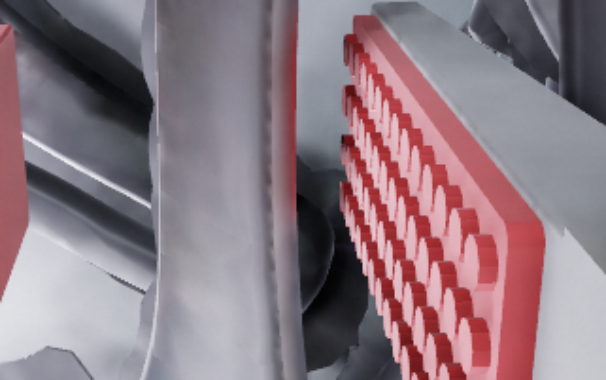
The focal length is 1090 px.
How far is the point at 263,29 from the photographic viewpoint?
0.089 metres

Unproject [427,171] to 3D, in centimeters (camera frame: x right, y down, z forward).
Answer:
(0.8, -0.1, 7.1)

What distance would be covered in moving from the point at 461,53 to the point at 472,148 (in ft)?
0.070

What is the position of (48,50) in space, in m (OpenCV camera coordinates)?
(-0.046, -0.025, 0.192)

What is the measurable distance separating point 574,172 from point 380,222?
29 millimetres

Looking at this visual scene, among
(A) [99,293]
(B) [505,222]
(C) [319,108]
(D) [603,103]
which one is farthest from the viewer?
(A) [99,293]

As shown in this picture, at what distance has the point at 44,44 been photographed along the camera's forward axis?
0.192m

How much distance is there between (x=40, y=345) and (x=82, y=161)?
3.71 inches

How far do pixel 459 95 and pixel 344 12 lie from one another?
0.124 m

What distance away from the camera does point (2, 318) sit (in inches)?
10.65

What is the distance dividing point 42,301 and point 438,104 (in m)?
0.201

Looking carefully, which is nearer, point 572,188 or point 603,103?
point 572,188

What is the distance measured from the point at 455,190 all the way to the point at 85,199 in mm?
146

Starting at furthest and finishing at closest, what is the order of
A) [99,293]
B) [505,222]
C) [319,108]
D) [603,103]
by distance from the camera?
[99,293]
[319,108]
[603,103]
[505,222]

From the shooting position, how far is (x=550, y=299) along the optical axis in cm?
5.7

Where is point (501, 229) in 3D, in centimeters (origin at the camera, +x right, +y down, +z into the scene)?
(1.0, 0.2, 5.8)

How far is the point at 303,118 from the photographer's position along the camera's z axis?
0.698ft

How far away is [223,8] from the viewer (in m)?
0.089

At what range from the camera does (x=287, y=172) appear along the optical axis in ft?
0.334

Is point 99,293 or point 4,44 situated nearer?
point 4,44

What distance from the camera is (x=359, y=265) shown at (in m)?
0.211

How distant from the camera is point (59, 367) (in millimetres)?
243

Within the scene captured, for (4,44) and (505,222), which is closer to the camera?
(505,222)
